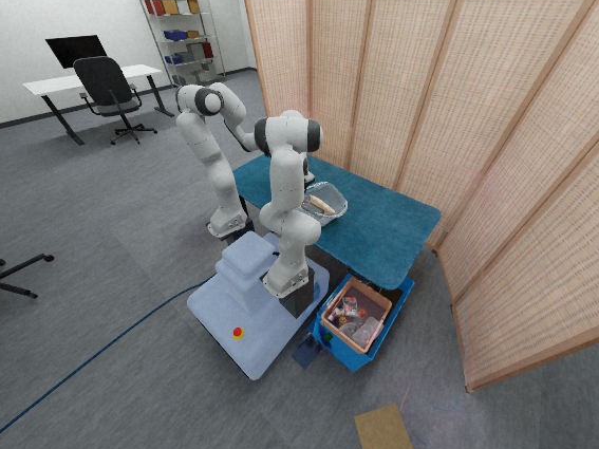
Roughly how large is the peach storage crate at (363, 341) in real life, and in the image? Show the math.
Physical size ≈ 31.6 cm
Opposite edges: (340, 339), (374, 290)
Size in pixels = √((374 − 340)² + (339 − 290)²) = 60 px
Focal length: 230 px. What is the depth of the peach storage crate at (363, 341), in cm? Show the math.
Distance = focal length × physical size ÷ size in pixels = 230 × 31.6 ÷ 60 = 121.1 cm
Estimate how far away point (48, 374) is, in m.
1.380
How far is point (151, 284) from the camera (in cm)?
180.9
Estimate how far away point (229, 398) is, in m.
1.303
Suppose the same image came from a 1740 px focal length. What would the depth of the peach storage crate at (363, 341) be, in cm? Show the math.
Distance = focal length × physical size ÷ size in pixels = 1740 × 31.6 ÷ 60 = 916.4 cm
